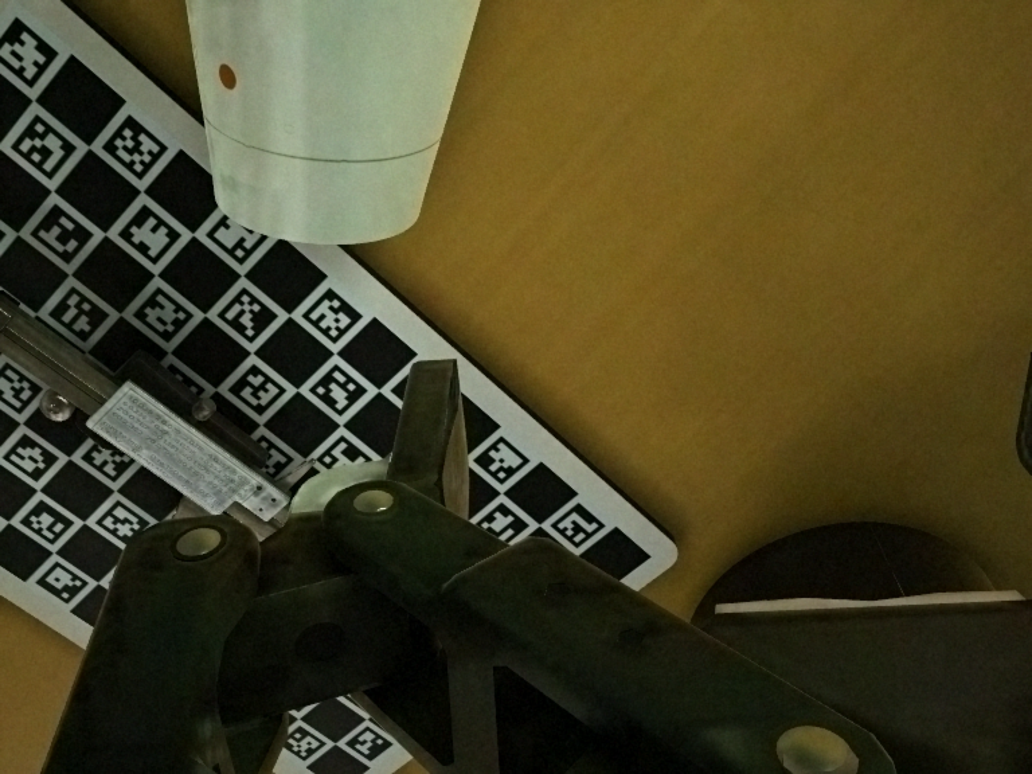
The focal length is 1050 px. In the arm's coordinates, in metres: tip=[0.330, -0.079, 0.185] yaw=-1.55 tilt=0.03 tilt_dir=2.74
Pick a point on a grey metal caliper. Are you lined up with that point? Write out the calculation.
Grey metal caliper: at (135, 393)
Spot straight below the gripper: (630, 110)
Offset right in the picture ≈ -0.166 m
Offset up in the picture ≈ -0.081 m
Picture right, in the arm's axes = (cos(yaw), sin(yaw)) = (cos(-1.55), sin(-1.55)) = (0.021, -1.000)
Picture up, in the arm's axes = (-sin(yaw), cos(yaw)) = (1.000, 0.021)
Move = offset right × picture right + offset up × picture up = -0.166 × (0.021, -1.000) + (-0.081) × (1.000, 0.021) = (-0.084, 0.164) m
New position = tip + move = (0.330, -0.079) + (-0.084, 0.164) = (0.246, 0.085) m
Length of the move = √((-0.084)² + 0.164²) = 0.184 m
Lined up (within 0.02 m)? 0.184 ≥ 0.02, so no
